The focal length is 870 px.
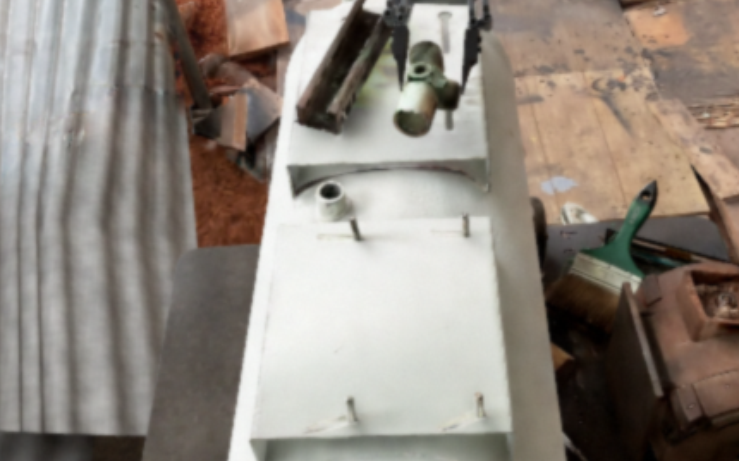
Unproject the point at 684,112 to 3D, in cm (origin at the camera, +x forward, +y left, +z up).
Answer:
(236.5, -88.1, 32.9)

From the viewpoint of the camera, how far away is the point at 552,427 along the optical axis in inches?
27.49

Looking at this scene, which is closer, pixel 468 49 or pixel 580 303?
pixel 468 49

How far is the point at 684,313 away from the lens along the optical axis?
2.913ft

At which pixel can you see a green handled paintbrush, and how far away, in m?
(583, 284), 1.111 m

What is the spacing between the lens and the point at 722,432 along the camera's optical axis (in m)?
0.840

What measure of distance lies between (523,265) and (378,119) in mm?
197

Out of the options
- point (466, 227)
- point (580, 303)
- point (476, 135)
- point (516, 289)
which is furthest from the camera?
point (580, 303)

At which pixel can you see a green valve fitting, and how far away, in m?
(421,81), 0.774 m

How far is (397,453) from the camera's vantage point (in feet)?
1.994

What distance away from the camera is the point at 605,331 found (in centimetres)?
108.2

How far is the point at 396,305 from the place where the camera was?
0.675 m

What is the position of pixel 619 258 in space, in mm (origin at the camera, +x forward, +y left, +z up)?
(1119, -328, -37)

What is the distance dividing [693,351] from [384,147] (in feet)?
1.251

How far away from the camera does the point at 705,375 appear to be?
33.43 inches

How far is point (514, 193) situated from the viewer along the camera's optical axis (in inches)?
33.80

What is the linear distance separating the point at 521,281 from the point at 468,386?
182 mm

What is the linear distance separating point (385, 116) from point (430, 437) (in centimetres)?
34.0

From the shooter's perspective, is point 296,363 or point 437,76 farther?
point 437,76
